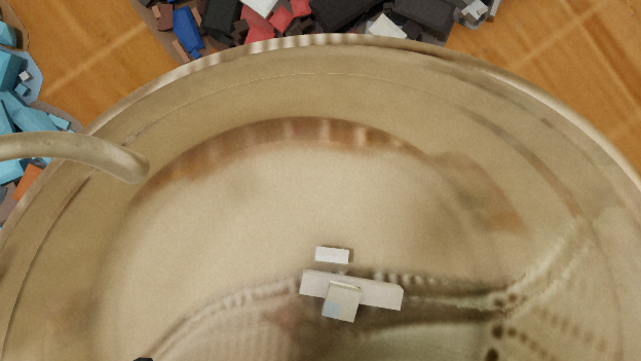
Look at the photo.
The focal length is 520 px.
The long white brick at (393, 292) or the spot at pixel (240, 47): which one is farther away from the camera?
long white brick at (393, 292)
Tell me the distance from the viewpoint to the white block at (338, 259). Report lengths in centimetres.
24.0
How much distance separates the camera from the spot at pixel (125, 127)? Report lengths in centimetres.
17.5
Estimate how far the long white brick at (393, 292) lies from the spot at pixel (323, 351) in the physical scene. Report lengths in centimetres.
4.6
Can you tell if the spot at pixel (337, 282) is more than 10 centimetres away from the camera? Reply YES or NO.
YES.
